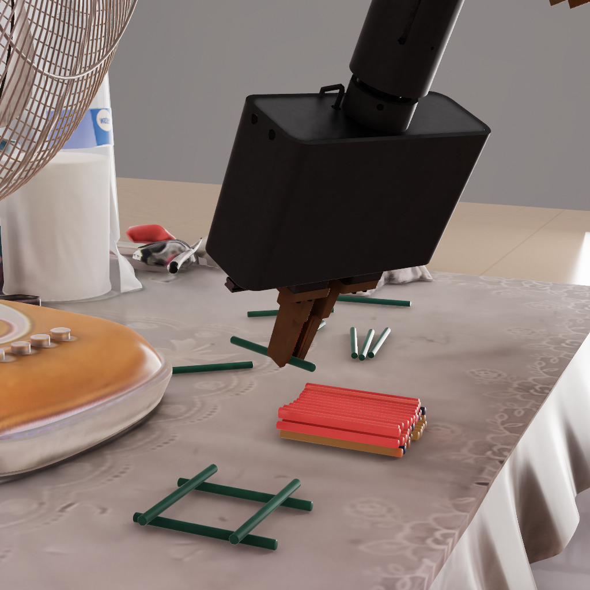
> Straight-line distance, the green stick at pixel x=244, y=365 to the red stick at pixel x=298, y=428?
Around 0.150 meters, point to point.
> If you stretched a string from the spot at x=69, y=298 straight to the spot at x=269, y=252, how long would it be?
Best guess: 0.480 meters.
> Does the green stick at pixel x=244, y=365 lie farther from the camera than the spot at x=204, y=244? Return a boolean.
False
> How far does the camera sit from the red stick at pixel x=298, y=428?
0.677 meters, roughly.
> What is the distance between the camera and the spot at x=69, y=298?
1.017 meters from the camera.
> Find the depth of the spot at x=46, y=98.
It's 0.663 meters away.
